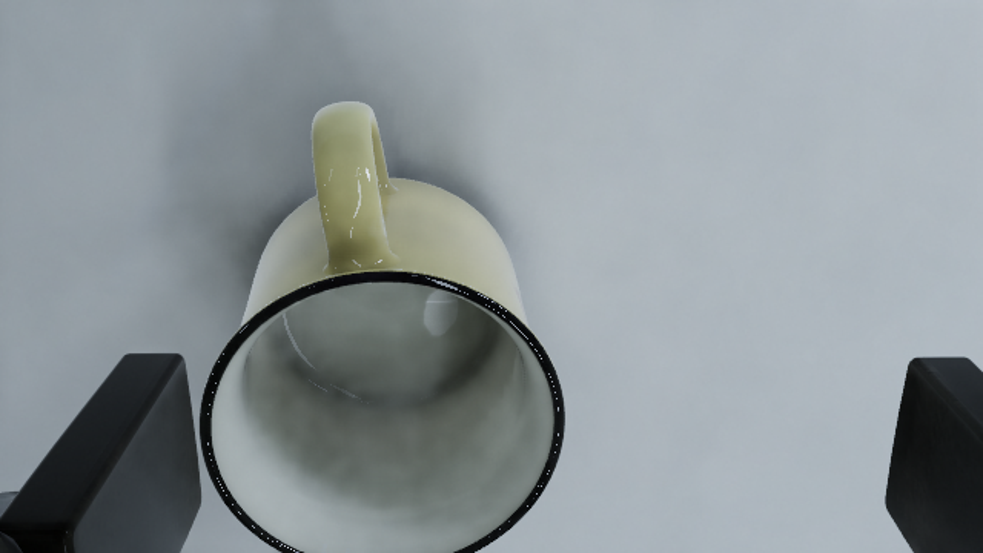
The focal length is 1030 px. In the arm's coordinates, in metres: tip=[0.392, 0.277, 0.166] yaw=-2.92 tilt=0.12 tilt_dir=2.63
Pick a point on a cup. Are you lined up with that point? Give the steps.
Cup: pixel (456, 404)
Spot straight below the gripper: (458, 39)
Offset right in the picture ≈ -0.003 m
Offset up in the picture ≈ -0.117 m
Picture right, in the arm's axes = (cos(yaw), sin(yaw)) = (cos(-2.92), sin(-2.92)) = (-0.976, -0.220)
Picture up, in the arm's axes = (-sin(yaw), cos(yaw)) = (0.220, -0.976)
Move = offset right × picture right + offset up × picture up = -0.003 × (-0.976, -0.220) + (-0.117) × (0.220, -0.976) = (-0.023, 0.115) m
New position = tip + move = (0.392, 0.277) + (-0.023, 0.115) = (0.369, 0.392) m
Length of the move = √((-0.023)² + 0.115²) = 0.117 m
Lined up (within 0.02 m)? 0.117 ≥ 0.02, so no
